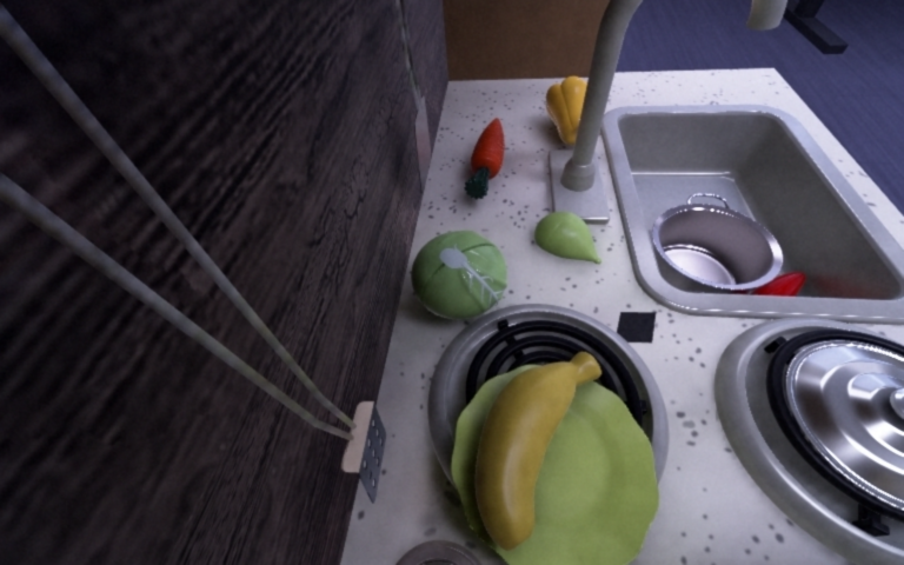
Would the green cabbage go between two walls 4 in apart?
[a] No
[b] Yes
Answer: [b] Yes
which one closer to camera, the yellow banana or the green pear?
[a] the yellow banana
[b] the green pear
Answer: [a] the yellow banana
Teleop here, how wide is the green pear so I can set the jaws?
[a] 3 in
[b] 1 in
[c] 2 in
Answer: [c] 2 in
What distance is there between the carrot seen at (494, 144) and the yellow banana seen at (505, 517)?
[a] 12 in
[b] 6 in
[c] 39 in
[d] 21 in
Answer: [a] 12 in
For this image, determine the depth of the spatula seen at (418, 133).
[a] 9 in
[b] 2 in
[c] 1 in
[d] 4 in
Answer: [a] 9 in
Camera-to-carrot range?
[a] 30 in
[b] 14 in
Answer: [b] 14 in
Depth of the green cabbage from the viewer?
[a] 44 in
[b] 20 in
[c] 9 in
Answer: [c] 9 in
